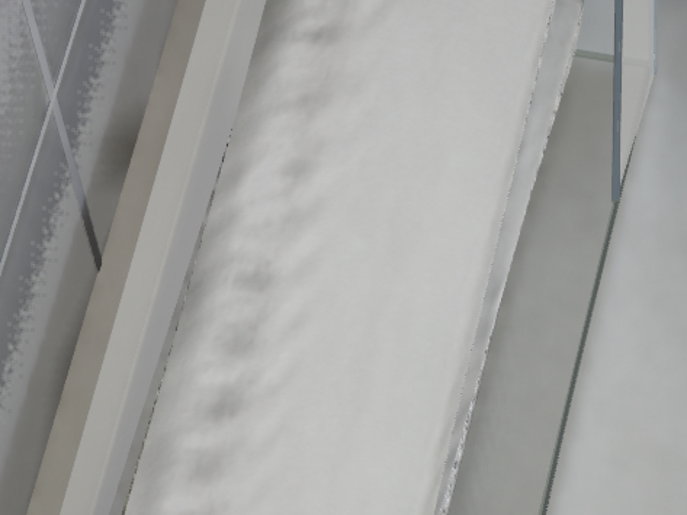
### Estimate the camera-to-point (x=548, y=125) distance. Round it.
About 1.09 meters.

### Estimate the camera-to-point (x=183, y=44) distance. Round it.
About 1.16 meters.

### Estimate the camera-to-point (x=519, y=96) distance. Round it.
About 1.05 meters.

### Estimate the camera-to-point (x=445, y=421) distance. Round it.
About 1.00 meters.

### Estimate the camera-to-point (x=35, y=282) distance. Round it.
About 1.05 meters.

